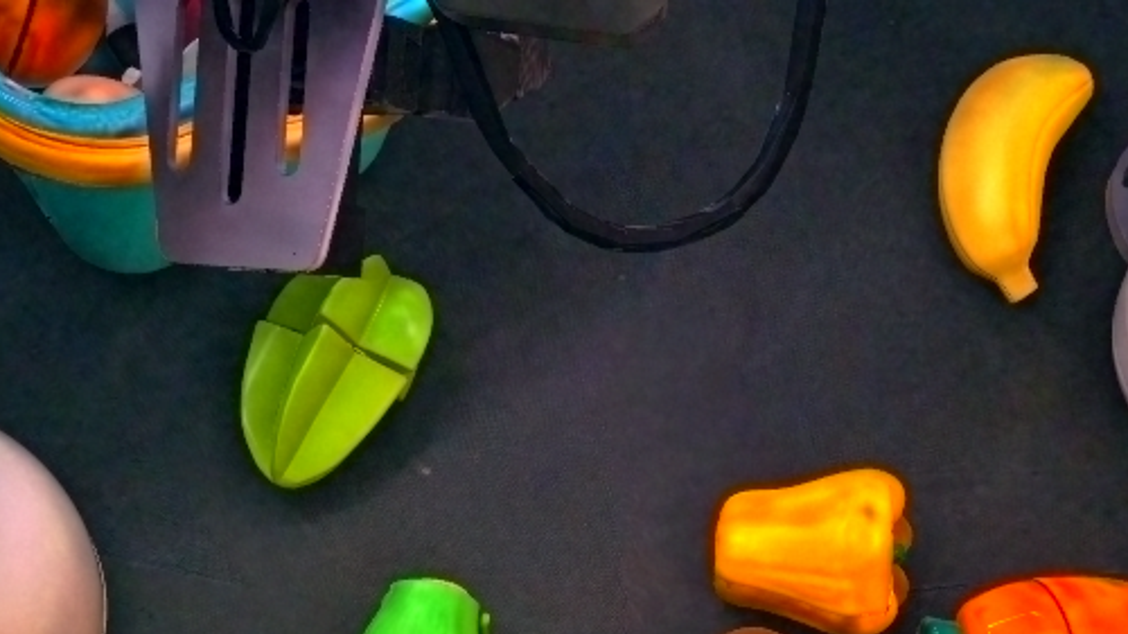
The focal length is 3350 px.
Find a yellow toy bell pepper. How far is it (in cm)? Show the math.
Position in the image: (765, 549)
Edges: (715, 542), (895, 542)
Size in the image = 895 - 715 = 180 px
Actual size ≈ 5.5 cm
Distance = focal length × actual size / size in the image = 3350 × 5.5 / 180 = 102.4 cm
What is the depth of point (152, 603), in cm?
101.2
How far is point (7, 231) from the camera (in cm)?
106.5
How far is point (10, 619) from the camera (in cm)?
94.0
